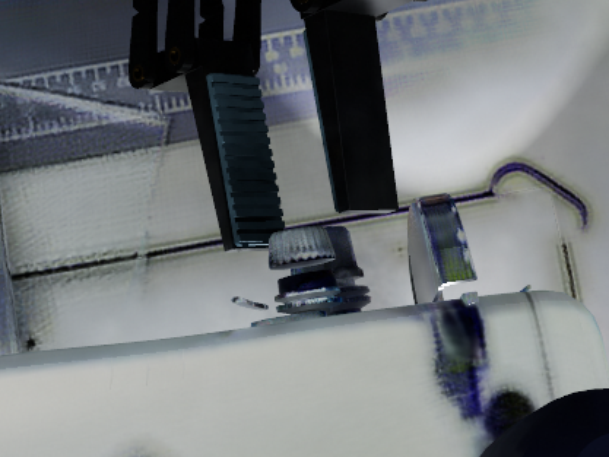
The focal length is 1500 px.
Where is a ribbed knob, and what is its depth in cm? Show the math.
Pixel: (288, 256)
Endpoints: (268, 252), (331, 242)
Size in the image = sqrt((331 - 268)^2 + (252 - 242)^2) = 64 px
Physical size: about 1.7 cm
Depth = focal length * physical size / size in the image = 1500 * 1.7 / 64 = 39.8 cm
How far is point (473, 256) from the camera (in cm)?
61.4
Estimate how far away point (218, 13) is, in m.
0.541
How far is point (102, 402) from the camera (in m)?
0.371
